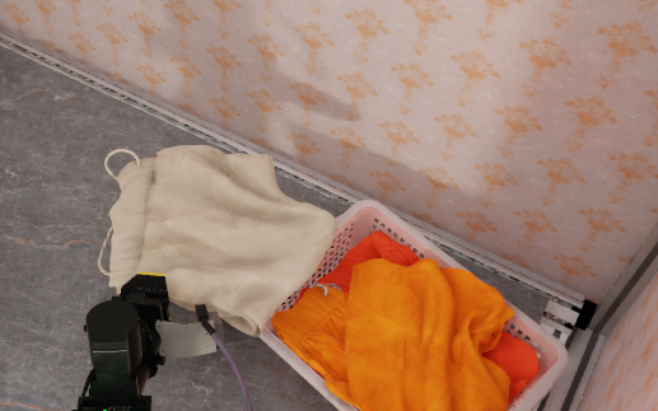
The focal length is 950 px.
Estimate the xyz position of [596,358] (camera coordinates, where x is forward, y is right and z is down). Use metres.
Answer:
(1.447, 0.372, 0.215)

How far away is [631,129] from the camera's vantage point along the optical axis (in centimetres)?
116.4

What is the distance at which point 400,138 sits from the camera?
1.38 meters

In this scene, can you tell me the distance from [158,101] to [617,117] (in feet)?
2.49

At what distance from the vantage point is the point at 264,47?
4.445 feet

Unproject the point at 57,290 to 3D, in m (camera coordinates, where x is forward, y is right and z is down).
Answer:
(1.368, -0.402, 0.127)

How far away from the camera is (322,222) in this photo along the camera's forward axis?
125.7 centimetres

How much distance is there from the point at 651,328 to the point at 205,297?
20.12 inches

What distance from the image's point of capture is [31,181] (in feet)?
4.80

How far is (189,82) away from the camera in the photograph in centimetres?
151.3

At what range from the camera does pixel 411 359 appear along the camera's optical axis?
4.154 ft

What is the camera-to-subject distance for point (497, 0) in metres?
1.10
